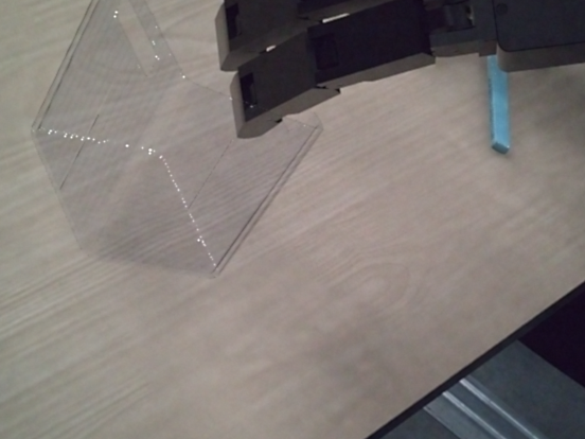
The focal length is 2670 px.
The depth of the spot at (24, 299) is 1.2 m.
The direct distance between the spot at (371, 101) and the spot at (244, 89) works out to 0.3 m.
The distance from the camera to the spot at (524, 429) comes out to 2.6 m.
The camera is separated from the spot at (515, 175) by 1.6 m.
The spot at (193, 387) has a depth from the camera of 1.3 m.
From the lens, the spot at (295, 247) is about 1.4 m away.
